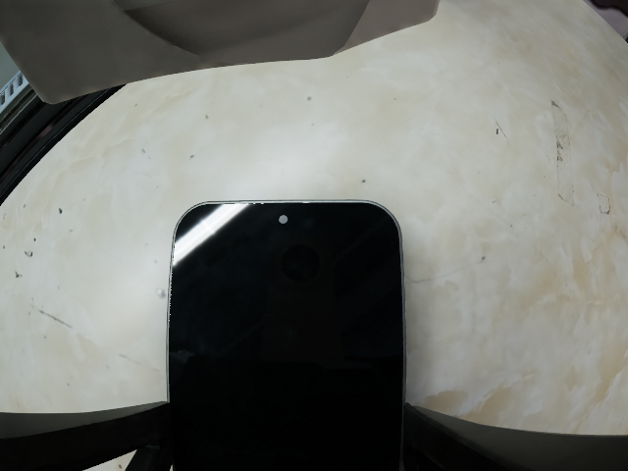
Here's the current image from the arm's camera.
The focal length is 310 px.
Is point [551, 327] or is point [627, 138] the farther one from the camera? Answer: Point [627, 138]
Depth estimate for point [41, 103], please. Use mm. Answer: 144 millimeters
distance camera point [519, 156]
Use mm. Answer: 129 millimeters
How far into the scene is point [466, 135], counting from the camera, in mm? Answer: 131 millimeters
